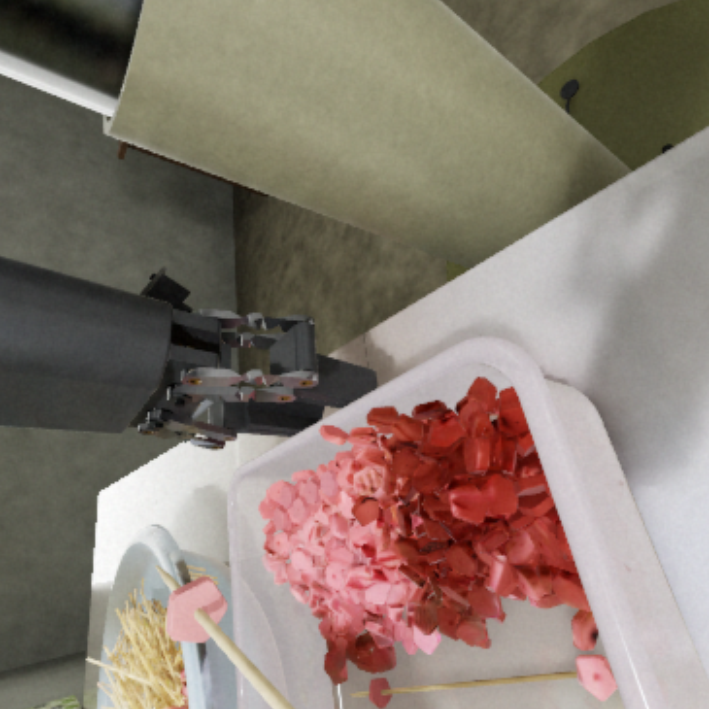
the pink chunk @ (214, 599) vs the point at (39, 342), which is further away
the point at (39, 342)

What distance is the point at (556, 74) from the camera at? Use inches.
roughly 27.6 inches

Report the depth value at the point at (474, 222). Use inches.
roughly 13.2 inches

